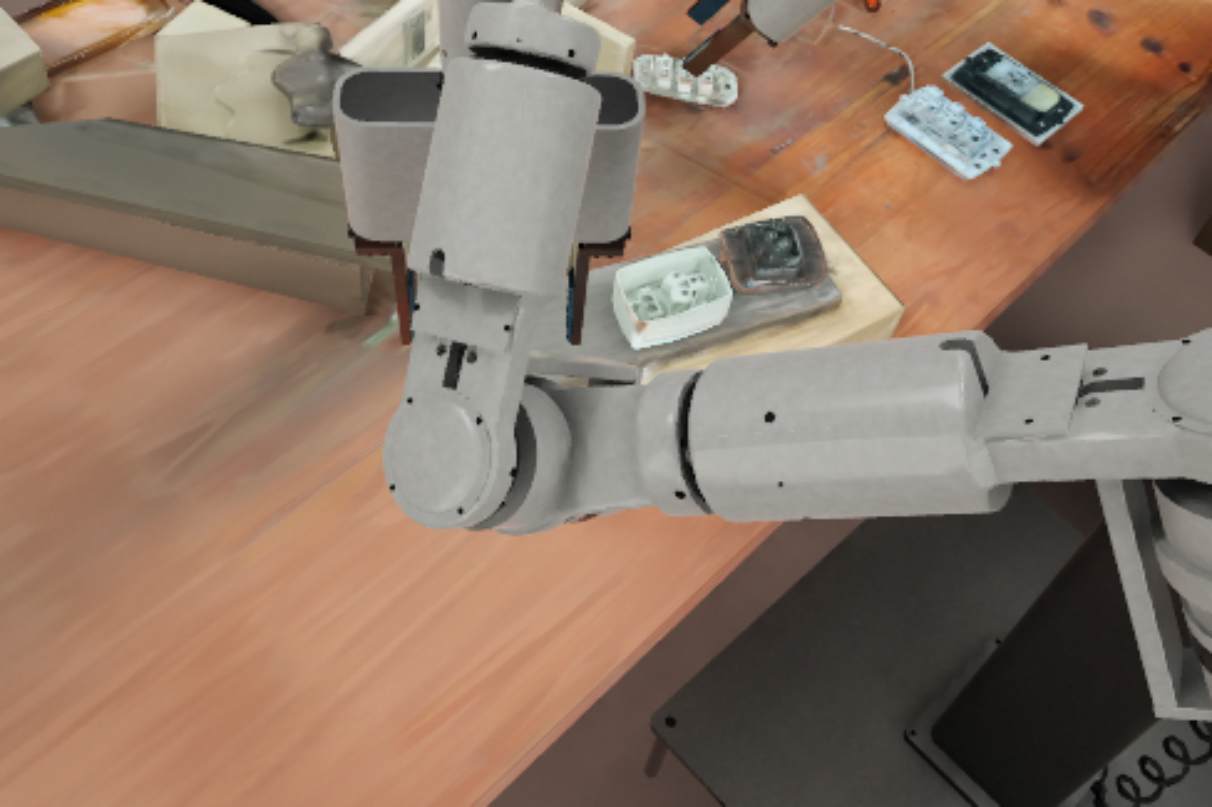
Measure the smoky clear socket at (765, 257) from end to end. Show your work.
Actual span ≈ 8.6 cm
Edges: (725, 264), (823, 248)
Apparent span = √((823 − 725)² + (264 − 248)²) = 99 px
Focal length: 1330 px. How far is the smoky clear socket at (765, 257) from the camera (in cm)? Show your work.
Depth = focal length × actual span / apparent span = 1330 × 8.6 / 99 = 115.5 cm
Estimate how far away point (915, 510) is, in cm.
53.2
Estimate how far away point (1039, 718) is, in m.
1.268
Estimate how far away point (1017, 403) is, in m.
0.512
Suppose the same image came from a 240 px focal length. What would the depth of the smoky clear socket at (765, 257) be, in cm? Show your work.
Depth = focal length × actual span / apparent span = 240 × 8.6 / 99 = 20.8 cm
